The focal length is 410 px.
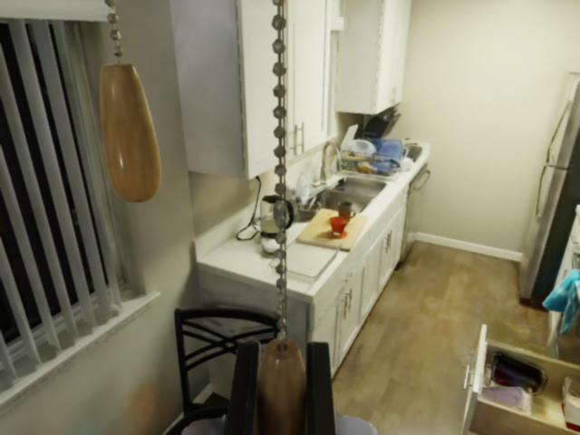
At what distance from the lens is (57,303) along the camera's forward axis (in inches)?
60.92

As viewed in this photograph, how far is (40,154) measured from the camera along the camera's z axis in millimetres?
1382

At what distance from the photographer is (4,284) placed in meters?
1.30

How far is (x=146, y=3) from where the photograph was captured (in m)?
1.48

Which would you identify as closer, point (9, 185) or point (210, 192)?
point (9, 185)

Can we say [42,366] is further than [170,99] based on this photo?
No

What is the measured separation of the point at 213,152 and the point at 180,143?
159 mm

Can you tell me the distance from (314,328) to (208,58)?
48.86 inches

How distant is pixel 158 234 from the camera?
1.76m

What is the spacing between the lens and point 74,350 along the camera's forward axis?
1.47 metres

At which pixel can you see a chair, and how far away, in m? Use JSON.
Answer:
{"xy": [191, 409], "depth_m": 1.807}

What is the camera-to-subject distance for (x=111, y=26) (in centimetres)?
137.4

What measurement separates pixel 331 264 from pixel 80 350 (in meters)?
1.12

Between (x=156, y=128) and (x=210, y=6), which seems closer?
(x=210, y=6)

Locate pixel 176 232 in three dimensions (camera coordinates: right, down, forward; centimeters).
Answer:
(-51.8, 6.8, 186.4)

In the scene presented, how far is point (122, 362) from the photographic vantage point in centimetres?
172.0

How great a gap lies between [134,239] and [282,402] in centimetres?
168.5

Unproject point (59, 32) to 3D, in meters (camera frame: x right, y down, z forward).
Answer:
(-0.717, -0.576, 1.271)
